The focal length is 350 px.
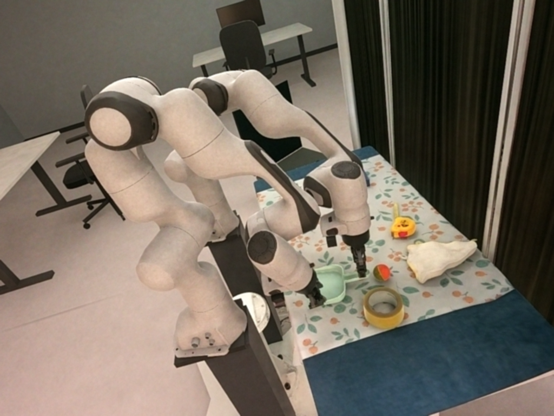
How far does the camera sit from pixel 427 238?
1.145m

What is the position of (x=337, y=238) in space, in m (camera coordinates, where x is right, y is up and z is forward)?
(0.214, -0.108, 1.246)

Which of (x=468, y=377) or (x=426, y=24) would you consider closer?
(x=468, y=377)

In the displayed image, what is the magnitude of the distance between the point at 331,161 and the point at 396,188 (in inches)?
22.14

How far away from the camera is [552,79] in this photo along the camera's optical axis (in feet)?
3.026

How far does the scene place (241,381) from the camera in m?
1.090

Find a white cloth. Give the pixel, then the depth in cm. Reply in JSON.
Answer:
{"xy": [430, 256], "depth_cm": 103.7}

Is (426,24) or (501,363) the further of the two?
(426,24)

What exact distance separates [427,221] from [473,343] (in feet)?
1.502

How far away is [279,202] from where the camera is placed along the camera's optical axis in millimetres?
815

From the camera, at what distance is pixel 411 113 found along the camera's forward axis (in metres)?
1.458

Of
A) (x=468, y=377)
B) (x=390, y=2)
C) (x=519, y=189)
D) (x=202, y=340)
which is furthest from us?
(x=390, y=2)

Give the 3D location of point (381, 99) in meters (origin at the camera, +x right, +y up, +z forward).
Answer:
(0.479, 0.497, 1.622)

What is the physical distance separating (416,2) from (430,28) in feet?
0.336

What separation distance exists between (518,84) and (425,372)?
2.756ft

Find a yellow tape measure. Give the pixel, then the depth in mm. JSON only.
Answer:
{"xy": [402, 226], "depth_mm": 1166}

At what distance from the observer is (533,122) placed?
102.6 centimetres

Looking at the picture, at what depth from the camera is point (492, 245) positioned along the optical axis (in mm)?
1404

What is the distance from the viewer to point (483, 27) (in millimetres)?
1050

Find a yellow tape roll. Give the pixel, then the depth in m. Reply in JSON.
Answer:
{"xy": [373, 316], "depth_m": 0.912}
